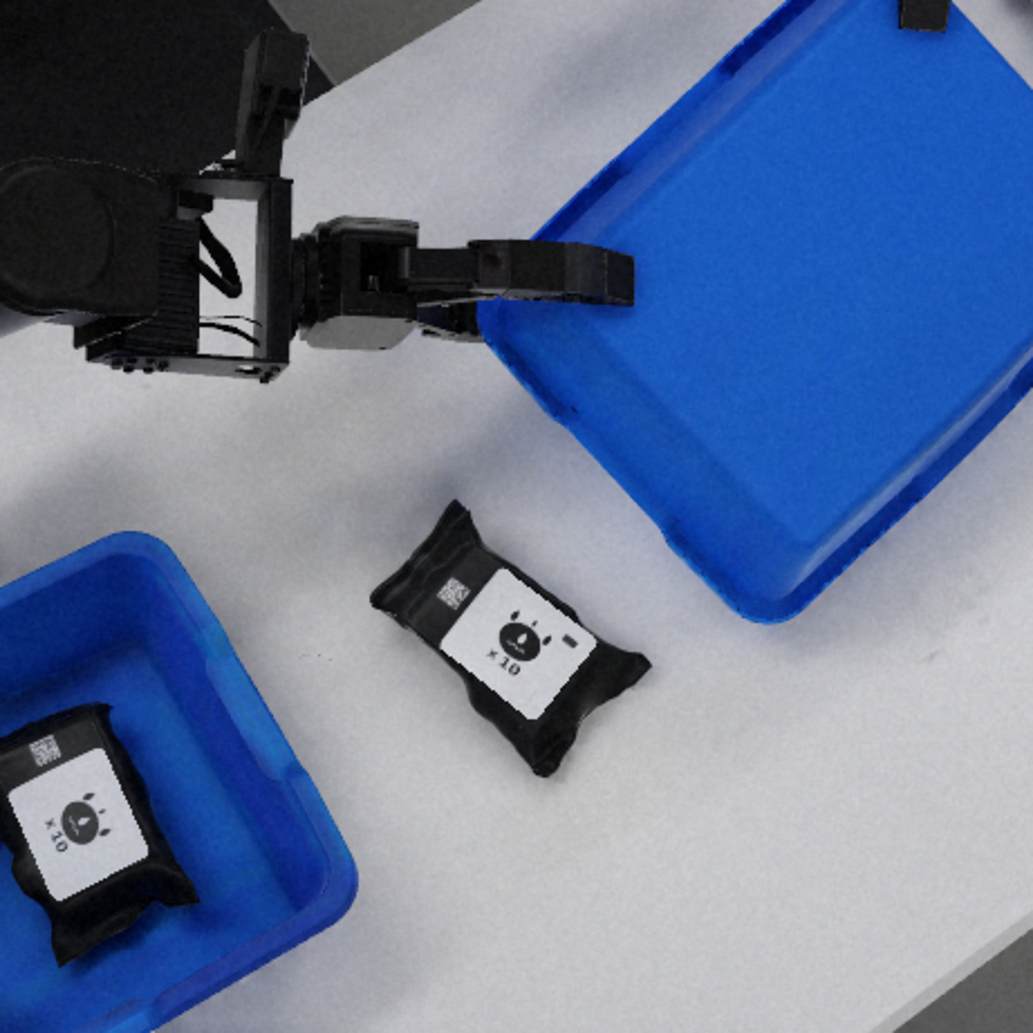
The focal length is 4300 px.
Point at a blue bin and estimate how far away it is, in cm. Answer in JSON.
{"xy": [774, 234], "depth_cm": 221.1}
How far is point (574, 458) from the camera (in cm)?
231.6
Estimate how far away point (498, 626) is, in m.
2.231
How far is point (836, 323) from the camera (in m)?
2.210
